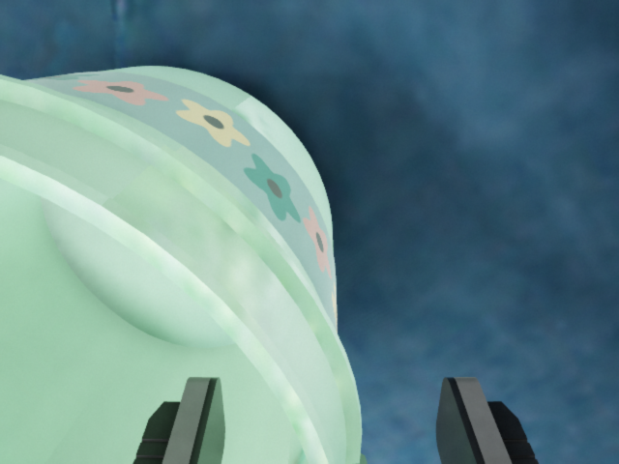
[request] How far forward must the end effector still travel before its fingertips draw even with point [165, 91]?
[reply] 4.6 cm
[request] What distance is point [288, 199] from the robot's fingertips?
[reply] 5.3 cm
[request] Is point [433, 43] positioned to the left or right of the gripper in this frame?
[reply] Right
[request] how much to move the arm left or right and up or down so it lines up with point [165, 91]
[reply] 4.1 cm to the left, 6.4 cm up
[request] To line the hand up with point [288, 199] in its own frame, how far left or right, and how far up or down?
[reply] 1.0 cm to the left, 4.0 cm up
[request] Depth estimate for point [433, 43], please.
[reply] 16.9 cm
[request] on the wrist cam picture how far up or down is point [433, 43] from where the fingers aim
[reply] 6.9 cm up
